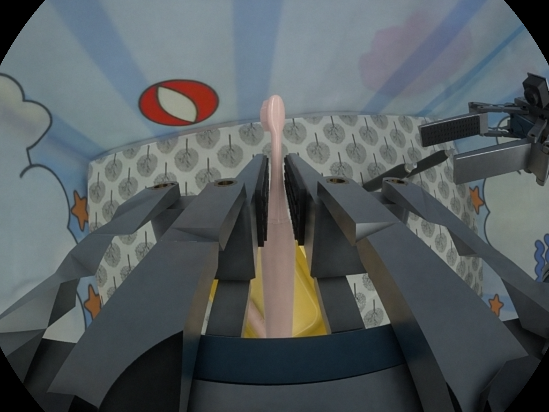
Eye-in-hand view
Q1. From this vantage point, how far off is the black toothbrush located at column 436, row 157?
A1. Approximately 32.1 centimeters

Q2. What's the z-distance of point column 236, row 247 from the camera?
A2. Approximately 5.2 centimeters

Q3. Guess how far point column 437, row 175 is from the lens.
A3. Approximately 44.6 centimeters

Q4. How much distance separates the camera from point column 214, row 137?
A4. Approximately 39.6 centimeters

Q5. Roughly how far is the black toothbrush located at column 436, row 157 from point column 295, row 161 in the actual scene?
A5. Approximately 38.0 centimeters

